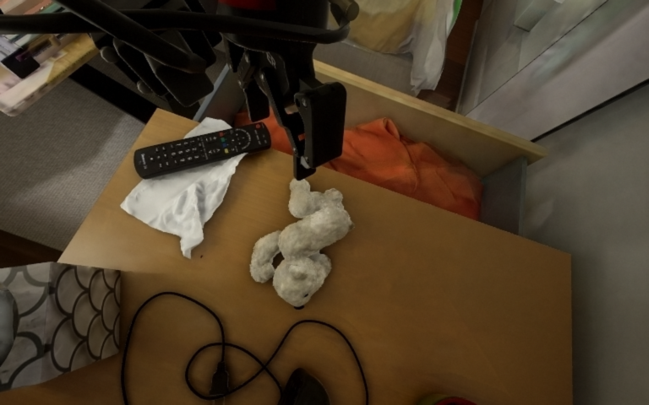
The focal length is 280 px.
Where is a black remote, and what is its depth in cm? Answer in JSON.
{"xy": [243, 143], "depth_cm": 46.5}
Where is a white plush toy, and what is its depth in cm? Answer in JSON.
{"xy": [293, 280], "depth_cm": 36.1}
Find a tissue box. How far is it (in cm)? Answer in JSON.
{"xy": [86, 298], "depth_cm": 31.9}
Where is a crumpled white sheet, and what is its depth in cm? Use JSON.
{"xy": [172, 197], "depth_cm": 43.9}
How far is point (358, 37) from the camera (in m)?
1.03
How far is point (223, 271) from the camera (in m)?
0.42
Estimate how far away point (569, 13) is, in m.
0.95
